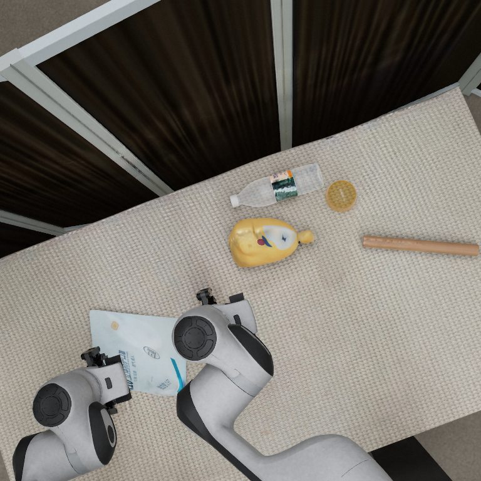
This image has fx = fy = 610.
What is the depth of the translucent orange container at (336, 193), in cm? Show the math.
Actual size ≈ 7.9 cm
Edges: (341, 180), (341, 212)
Size in pixels = 212 - 180 = 32 px
Depth = focal length * actual size / size in pixels = 610 * 7.9 / 32 = 150.6 cm
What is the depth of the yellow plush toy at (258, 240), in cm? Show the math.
Actual size ≈ 19.8 cm
Edges: (229, 245), (313, 233)
Size in pixels = sqrt((313 - 229)^2 + (245 - 233)^2) = 85 px
Depth = focal length * actual size / size in pixels = 610 * 19.8 / 85 = 142.1 cm
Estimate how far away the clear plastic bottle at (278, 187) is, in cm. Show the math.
Actual size ≈ 20.7 cm
Edges: (237, 200), (321, 174)
Size in pixels = sqrt((321 - 237)^2 + (200 - 174)^2) = 88 px
Depth = focal length * actual size / size in pixels = 610 * 20.7 / 88 = 143.5 cm
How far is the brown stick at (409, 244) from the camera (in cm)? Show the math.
Actual size ≈ 26.8 cm
Edges: (362, 240), (478, 250)
Size in pixels = sqrt((478 - 362)^2 + (250 - 240)^2) = 116 px
Depth = focal length * actual size / size in pixels = 610 * 26.8 / 116 = 140.9 cm
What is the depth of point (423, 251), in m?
1.436
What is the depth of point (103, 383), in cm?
117.0
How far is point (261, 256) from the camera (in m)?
1.398
